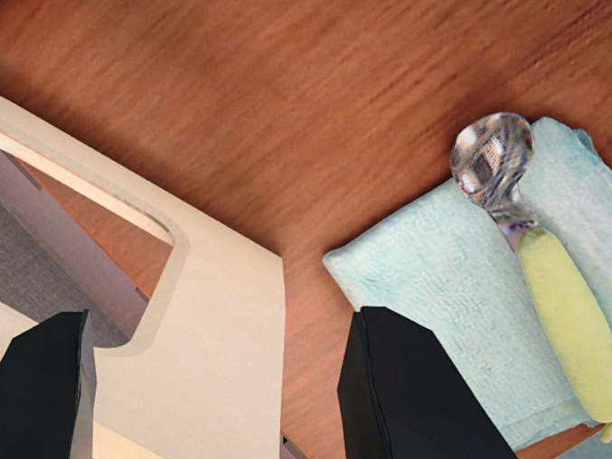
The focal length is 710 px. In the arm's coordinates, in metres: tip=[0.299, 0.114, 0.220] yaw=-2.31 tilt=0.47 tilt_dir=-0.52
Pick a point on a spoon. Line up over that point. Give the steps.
Spoon: at (597, 369)
Spot straight below the gripper: (259, 149)
Error right in the image: about 0.129 m
Error up in the image: about -0.078 m
Image right, in the arm's axes = (cos(yaw), sin(yaw)) = (cos(-2.31), sin(-2.31)) = (-0.674, -0.739)
Image up, in the arm's axes = (-sin(yaw), cos(yaw)) = (0.739, -0.674)
Move = error right * image right + error up * image up = 0.129 * (-0.674, -0.739) + (-0.078) * (0.739, -0.674) = (-0.145, -0.043) m
Target = tip + move = (0.299, 0.114) + (-0.145, -0.043) = (0.154, 0.071) m
Length of the move = sqrt((-0.145)^2 + (-0.043)^2) = 0.151 m
Lined up before the move (within 0.02 m)? 0.151 >= 0.02, so no
